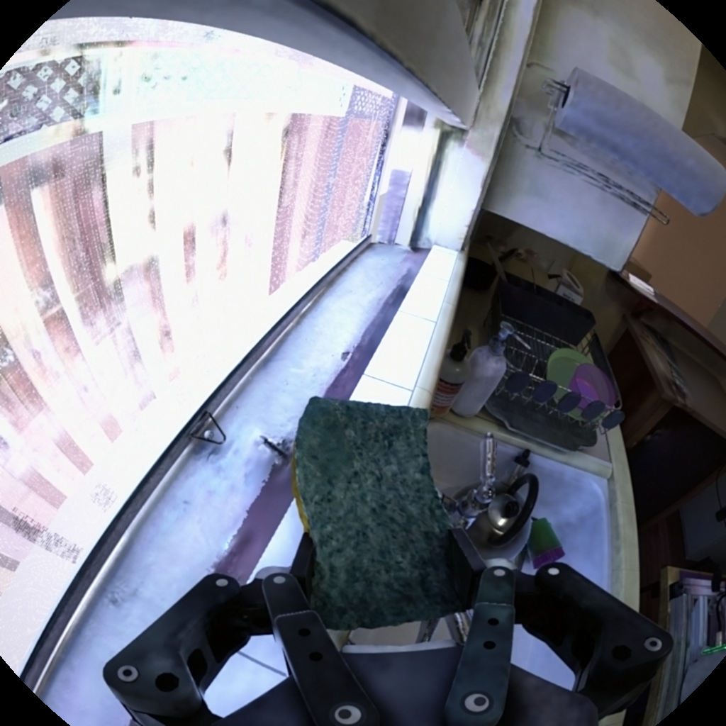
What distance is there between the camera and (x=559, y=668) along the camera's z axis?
0.320 meters

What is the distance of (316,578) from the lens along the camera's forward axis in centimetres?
10.4

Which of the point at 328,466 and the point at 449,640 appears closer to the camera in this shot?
the point at 449,640

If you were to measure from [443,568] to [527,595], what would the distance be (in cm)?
4.5

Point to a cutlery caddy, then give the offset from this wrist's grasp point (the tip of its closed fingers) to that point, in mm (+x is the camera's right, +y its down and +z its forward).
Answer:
(554,308), offset (493, -229, 596)

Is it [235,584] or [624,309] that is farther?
[624,309]

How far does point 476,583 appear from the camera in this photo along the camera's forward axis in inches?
3.61

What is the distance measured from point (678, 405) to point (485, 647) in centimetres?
146.0

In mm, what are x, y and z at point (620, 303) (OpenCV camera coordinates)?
(1329, -309, 1265)

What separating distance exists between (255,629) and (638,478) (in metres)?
1.883

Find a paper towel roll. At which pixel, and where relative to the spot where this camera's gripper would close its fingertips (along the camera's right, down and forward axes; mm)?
(611, 131), offset (325, -397, 124)

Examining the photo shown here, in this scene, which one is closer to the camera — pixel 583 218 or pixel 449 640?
pixel 449 640

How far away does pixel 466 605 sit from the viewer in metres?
0.093

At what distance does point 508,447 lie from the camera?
592 millimetres

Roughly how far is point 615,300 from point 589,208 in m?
1.216

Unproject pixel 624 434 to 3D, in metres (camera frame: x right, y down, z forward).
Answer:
(1.181, 0.321, 1.087)

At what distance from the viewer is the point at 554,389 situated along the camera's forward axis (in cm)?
50.8

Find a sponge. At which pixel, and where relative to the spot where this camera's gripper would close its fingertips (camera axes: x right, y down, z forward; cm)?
[366, 548], offset (-0.8, -0.9, -1.8)

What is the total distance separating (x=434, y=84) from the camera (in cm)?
12.0

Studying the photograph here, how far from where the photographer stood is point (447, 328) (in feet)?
1.083
